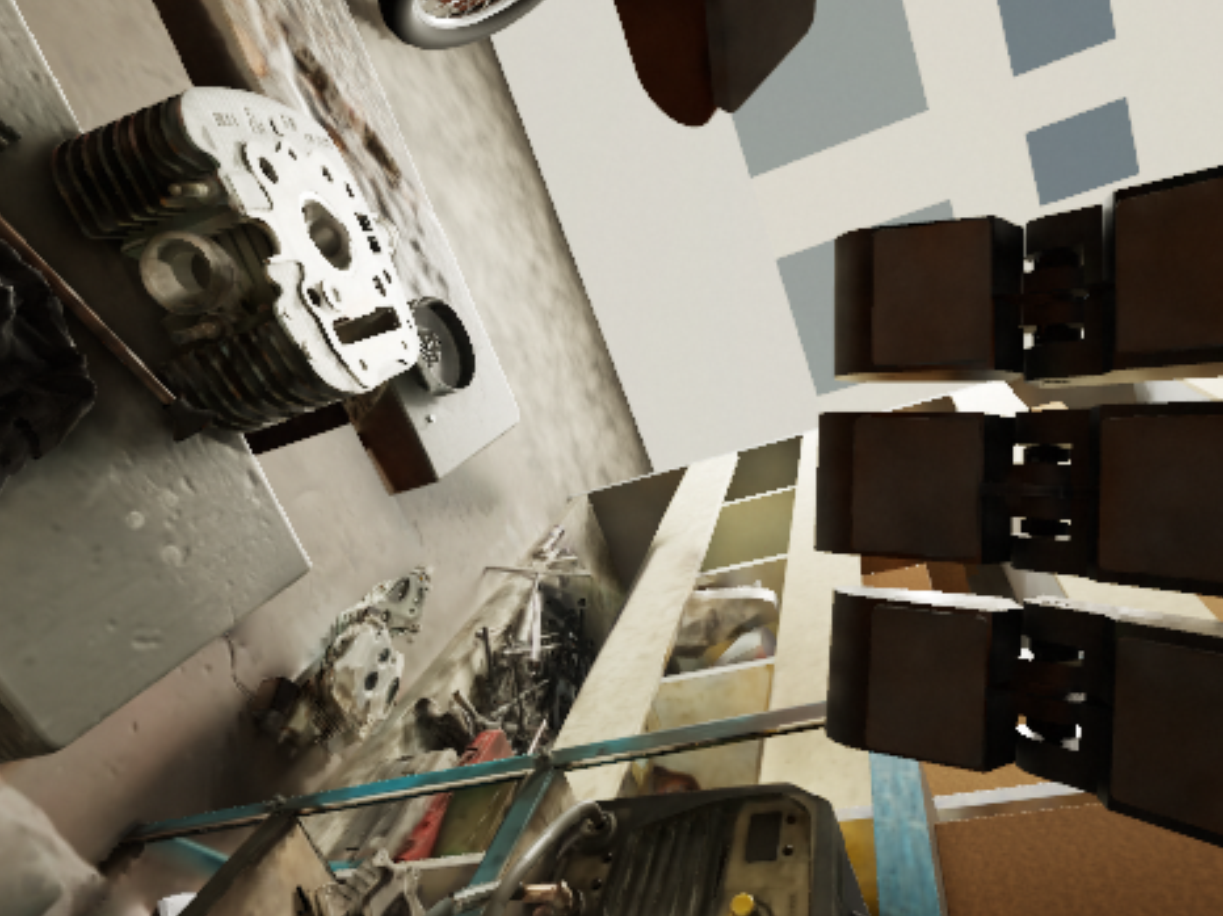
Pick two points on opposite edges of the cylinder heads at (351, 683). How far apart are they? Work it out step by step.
True size ≈ 13.9 cm
Edges: (322, 657), (387, 716)
Size in the image = √((387 - 322)² + (716 - 657)²) = 88 px
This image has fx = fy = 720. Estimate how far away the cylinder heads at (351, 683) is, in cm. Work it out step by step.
Distance = focal length · true size / size in the image = 720 · 13.9 / 88 = 113.7 cm
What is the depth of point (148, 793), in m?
0.886
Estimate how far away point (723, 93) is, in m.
0.109
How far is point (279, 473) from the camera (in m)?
1.195
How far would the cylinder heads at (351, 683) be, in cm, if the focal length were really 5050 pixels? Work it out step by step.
Distance = focal length · true size / size in the image = 5050 · 13.9 / 88 = 797.7 cm
